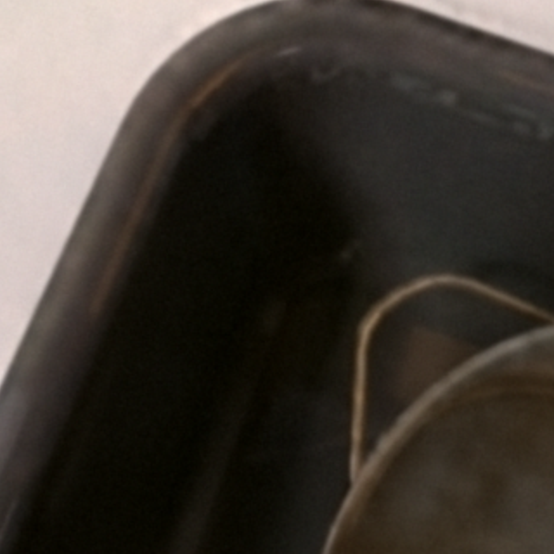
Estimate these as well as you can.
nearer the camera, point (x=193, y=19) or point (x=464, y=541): Point (x=193, y=19).
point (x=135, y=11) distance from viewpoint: 10.3 centimetres.
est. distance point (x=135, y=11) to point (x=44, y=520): 8.4 centimetres.
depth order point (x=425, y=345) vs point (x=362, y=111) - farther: Point (x=425, y=345).
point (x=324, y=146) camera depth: 11.4 centimetres.
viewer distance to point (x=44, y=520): 8.1 centimetres.
